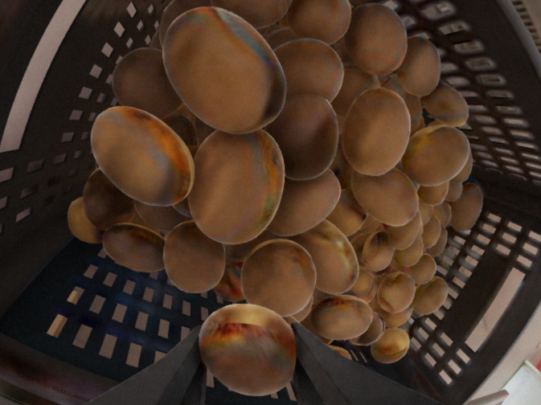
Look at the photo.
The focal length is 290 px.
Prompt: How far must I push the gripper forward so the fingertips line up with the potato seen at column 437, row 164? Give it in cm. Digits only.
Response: 8.9

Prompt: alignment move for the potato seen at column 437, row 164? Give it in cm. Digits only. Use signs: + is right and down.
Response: (14.2, -6.6)

